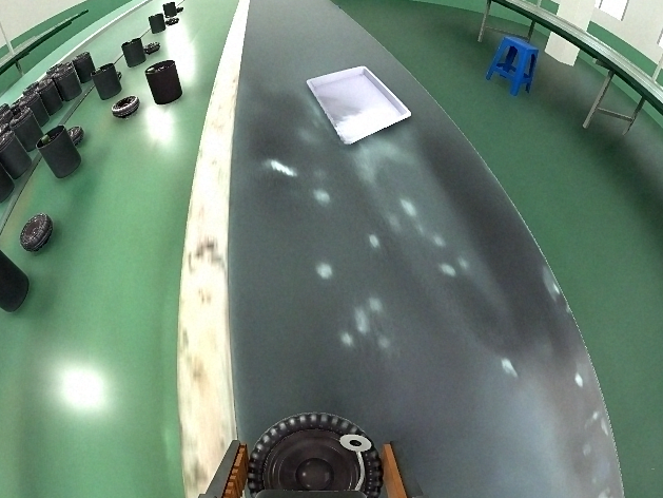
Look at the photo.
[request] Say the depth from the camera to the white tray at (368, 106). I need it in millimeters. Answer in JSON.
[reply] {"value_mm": 444}
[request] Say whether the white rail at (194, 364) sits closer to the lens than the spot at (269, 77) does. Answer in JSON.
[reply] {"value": true}
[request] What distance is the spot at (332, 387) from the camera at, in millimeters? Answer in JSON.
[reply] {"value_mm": 219}
